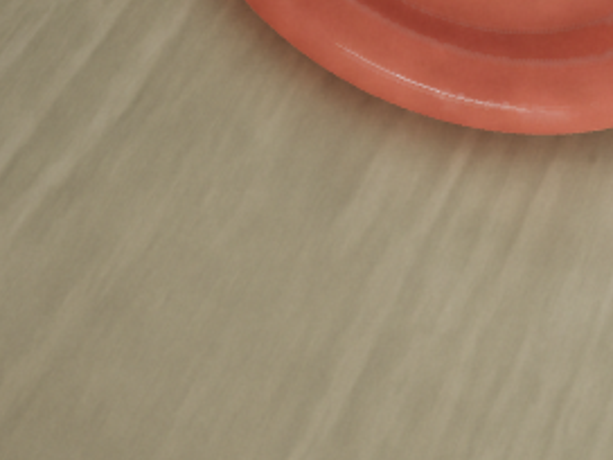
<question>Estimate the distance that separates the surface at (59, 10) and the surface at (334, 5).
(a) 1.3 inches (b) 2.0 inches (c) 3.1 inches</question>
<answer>(b)</answer>
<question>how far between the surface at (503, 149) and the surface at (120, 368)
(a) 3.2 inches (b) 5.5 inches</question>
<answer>(a)</answer>
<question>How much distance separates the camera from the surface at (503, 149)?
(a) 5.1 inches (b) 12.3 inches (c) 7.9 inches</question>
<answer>(c)</answer>
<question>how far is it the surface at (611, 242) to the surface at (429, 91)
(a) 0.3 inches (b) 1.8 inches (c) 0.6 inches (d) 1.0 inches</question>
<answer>(b)</answer>
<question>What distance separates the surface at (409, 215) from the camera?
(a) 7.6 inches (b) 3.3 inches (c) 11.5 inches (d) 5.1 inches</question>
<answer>(a)</answer>
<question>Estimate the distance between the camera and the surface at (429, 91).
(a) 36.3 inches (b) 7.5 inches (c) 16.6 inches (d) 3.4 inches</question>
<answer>(b)</answer>
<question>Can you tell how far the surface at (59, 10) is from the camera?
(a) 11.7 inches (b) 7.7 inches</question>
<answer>(b)</answer>
